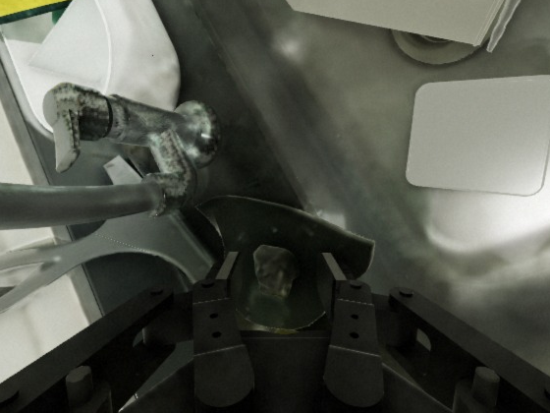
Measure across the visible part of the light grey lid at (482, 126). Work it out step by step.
Real size ≈ 10.0 cm
Edges: (476, 191), (488, 78)
Size in pixels = √((488 − 476)² + (191 − 78)²) = 114 px
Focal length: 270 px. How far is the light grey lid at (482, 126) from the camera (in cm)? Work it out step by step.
Distance = focal length × real size ÷ size in pixels = 270 × 10.0 ÷ 114 = 23.7 cm
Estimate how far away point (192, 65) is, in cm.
21.1
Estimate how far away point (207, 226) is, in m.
0.22
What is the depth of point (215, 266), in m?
0.14
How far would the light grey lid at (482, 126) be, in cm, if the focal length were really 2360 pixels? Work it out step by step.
Distance = focal length × real size ÷ size in pixels = 2360 × 10.0 ÷ 114 = 207.0 cm
